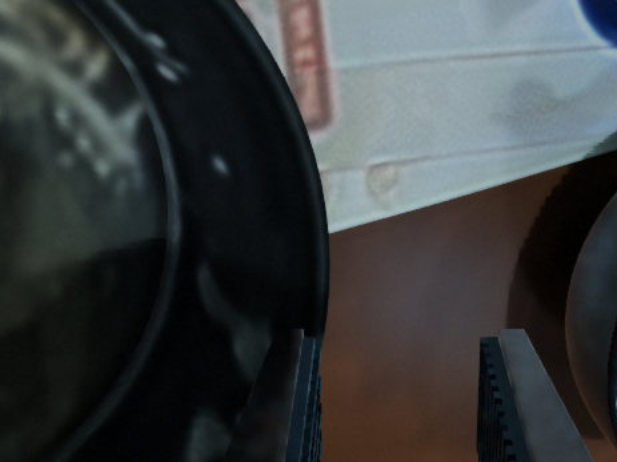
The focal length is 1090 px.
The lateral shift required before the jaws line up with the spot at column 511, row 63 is 3.4cm right.
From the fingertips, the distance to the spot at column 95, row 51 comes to 10.9cm.
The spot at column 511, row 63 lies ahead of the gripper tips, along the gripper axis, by 13.6cm.
